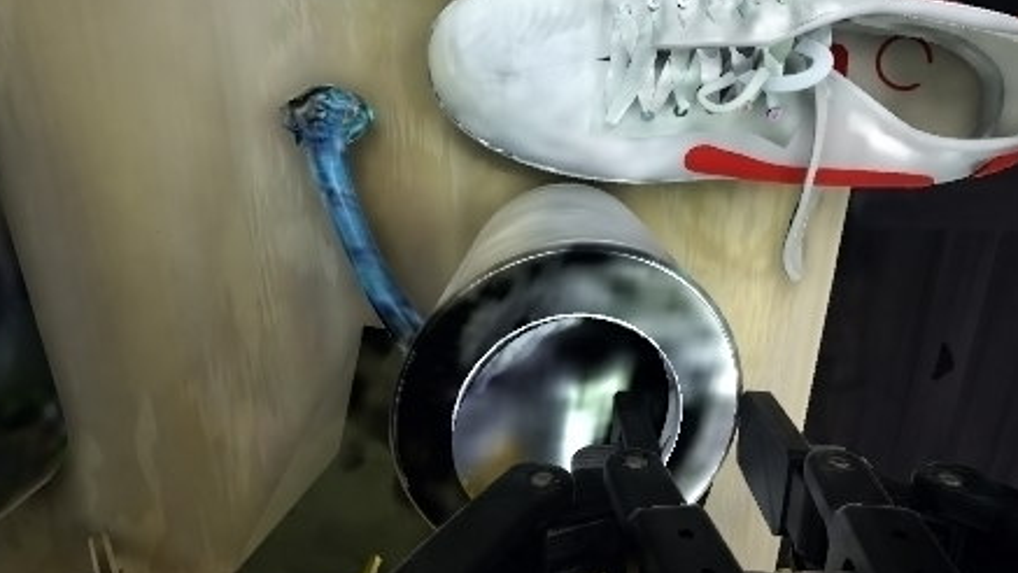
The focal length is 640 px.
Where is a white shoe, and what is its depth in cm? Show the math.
Pixel: (637, 98)
Endpoints: (426, 65), (1012, 163)
Size in pixels = sqrt((1012 - 426)^2 + (163 - 65)^2) = 594 px
Actual size: about 22.4 cm
Depth = focal length * actual size / size in pixels = 640 * 22.4 / 594 = 24.1 cm
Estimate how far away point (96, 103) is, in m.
0.282
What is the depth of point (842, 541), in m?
0.105
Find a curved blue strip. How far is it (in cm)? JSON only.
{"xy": [313, 129], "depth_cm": 26.8}
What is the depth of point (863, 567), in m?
0.095
